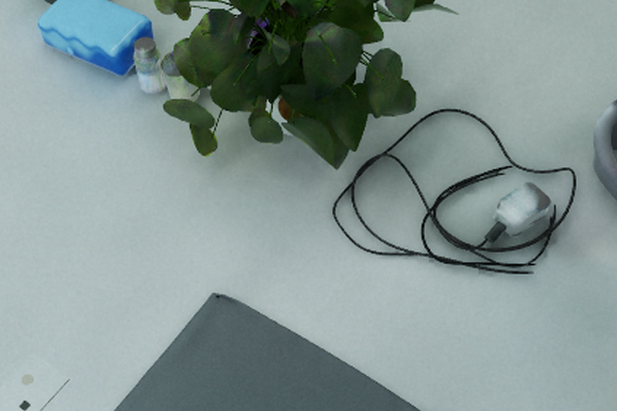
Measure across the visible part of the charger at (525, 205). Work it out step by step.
Real span ≈ 6.3 cm
Edge pixels: (505, 225), (541, 190)
Span in the image = √((541 − 505)² + (225 − 190)²) = 50 px
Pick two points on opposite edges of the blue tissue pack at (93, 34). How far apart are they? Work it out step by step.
Real span ≈ 9.8 cm
Edge pixels: (83, 60), (108, 1)
Span in the image = √((108 − 83)² + (60 − 1)²) = 64 px
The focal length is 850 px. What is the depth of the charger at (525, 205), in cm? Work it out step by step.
Depth = focal length × real span / span in the image = 850 × 6.3 / 50 = 107.1 cm
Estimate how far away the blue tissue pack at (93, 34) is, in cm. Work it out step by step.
Depth = focal length × real span / span in the image = 850 × 9.8 / 64 = 130.2 cm
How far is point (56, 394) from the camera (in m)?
1.043
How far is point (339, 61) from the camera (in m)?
0.986
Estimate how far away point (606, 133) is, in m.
1.107
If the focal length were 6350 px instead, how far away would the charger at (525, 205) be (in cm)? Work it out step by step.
Depth = focal length × real span / span in the image = 6350 × 6.3 / 50 = 800.1 cm
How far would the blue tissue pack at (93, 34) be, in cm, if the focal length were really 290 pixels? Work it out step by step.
Depth = focal length × real span / span in the image = 290 × 9.8 / 64 = 44.4 cm
